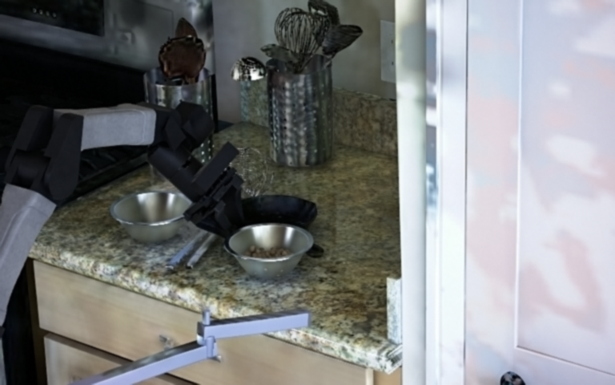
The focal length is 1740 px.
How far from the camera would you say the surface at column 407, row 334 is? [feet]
Approx. 8.2 ft.

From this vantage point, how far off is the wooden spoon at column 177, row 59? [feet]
Approx. 9.9 ft.

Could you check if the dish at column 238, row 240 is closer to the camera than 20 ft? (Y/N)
Y.

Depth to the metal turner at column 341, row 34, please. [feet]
Approx. 9.9 ft.

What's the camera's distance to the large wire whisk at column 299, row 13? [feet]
Approx. 10.1 ft.

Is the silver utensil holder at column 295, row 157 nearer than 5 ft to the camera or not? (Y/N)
N.

